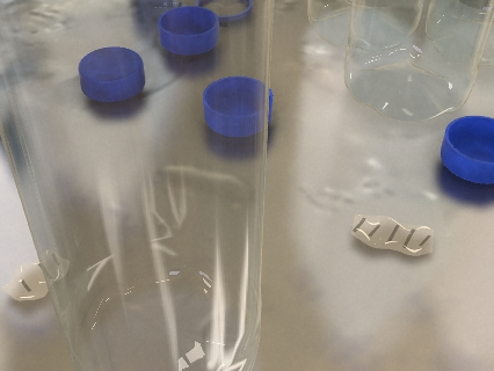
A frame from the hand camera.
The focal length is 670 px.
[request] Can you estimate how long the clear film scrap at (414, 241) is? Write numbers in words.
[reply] twenty-eight millimetres
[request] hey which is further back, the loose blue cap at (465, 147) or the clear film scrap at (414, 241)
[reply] the loose blue cap
